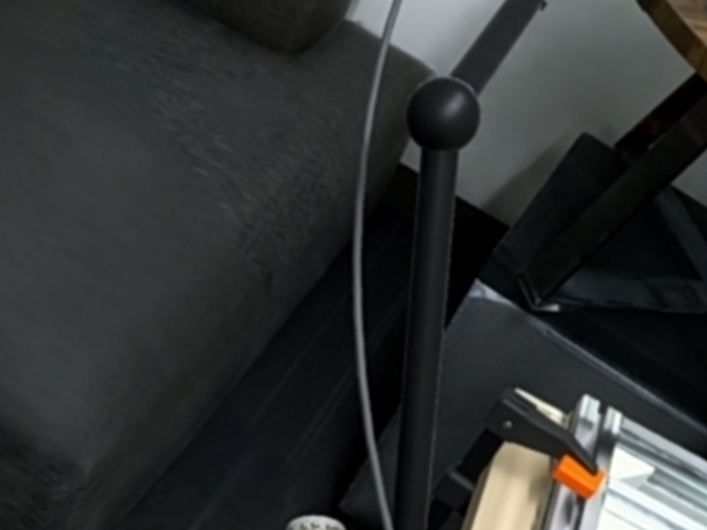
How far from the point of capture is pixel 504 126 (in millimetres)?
2299

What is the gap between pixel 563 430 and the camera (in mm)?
949

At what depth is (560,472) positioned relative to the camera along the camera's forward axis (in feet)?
3.094

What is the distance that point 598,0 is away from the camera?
210.1 cm

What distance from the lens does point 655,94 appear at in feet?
7.043

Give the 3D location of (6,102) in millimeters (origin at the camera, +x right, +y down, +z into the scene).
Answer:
(-483, -226, 1716)

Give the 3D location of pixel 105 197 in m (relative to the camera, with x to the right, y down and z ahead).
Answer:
(-0.336, -0.091, 1.662)

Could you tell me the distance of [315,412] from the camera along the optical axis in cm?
202.3

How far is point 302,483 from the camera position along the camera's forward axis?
1.907 meters

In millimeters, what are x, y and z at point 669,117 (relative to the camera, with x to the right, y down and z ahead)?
(440, -204, 1708)

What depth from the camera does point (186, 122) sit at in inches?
72.40

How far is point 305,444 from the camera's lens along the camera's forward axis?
196.5 centimetres
